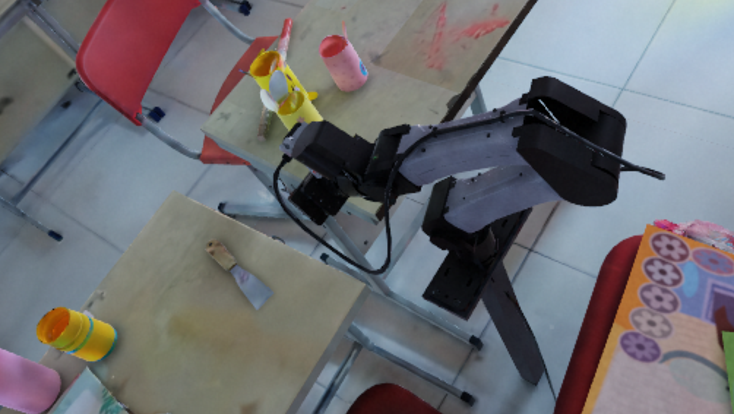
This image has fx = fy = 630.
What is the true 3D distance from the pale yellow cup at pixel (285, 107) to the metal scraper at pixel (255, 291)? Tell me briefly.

13.0 in or so.

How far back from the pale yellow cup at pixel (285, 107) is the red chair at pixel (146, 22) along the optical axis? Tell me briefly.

Around 23.9 in, I think.

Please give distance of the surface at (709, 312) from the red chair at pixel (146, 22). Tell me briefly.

I'd say 60.6 in.

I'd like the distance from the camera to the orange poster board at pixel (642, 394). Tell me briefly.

I'd estimate 41.5 in.

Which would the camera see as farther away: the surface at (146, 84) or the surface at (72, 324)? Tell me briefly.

It would be the surface at (146, 84).

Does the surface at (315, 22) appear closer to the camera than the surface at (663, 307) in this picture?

No.

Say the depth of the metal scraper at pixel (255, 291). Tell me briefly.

That's 42.5 in.

